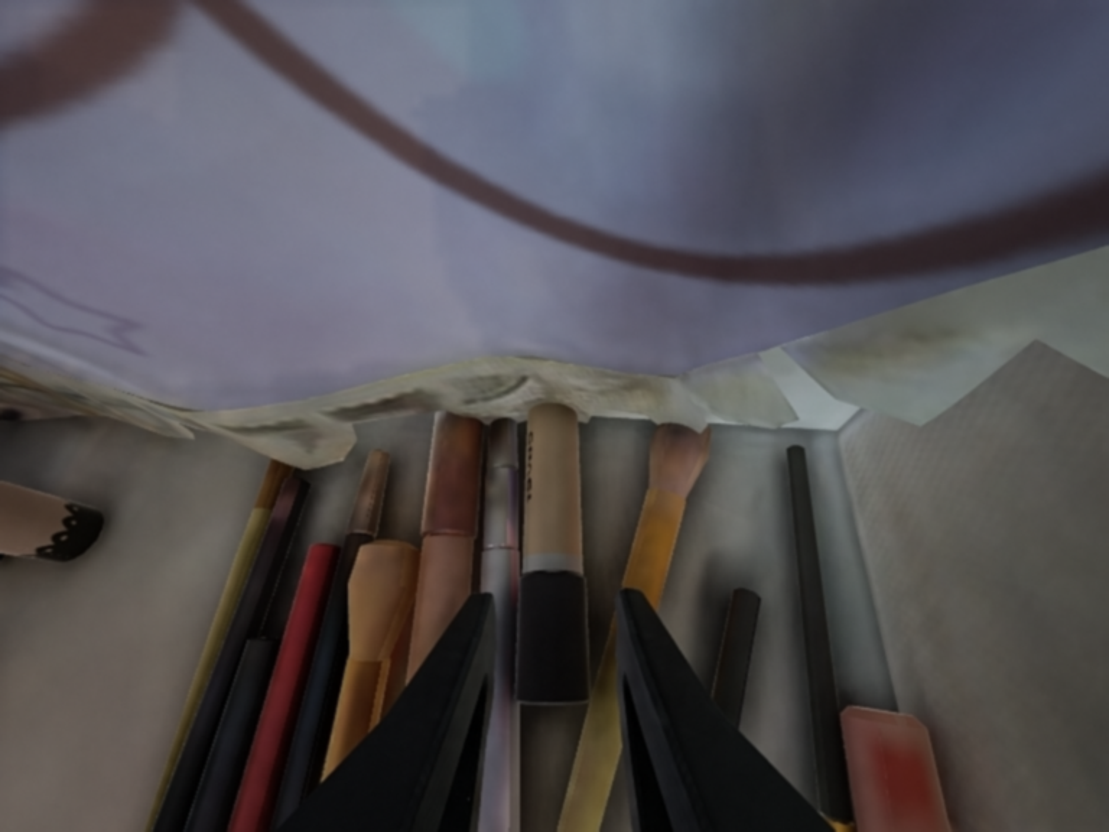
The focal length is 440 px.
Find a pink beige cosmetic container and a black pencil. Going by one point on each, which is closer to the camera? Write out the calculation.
Pink beige cosmetic container: at (59, 525), depth ≈ 13.8 cm
Black pencil: at (259, 665), depth ≈ 11.7 cm
Compare the depths: 11.7 < 13.8
Answer: black pencil
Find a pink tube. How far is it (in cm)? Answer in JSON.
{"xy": [880, 737], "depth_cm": 9.4}
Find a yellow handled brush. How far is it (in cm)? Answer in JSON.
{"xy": [679, 451], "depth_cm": 12.7}
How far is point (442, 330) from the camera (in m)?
0.106
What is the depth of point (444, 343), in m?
0.111
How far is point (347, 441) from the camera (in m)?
0.135
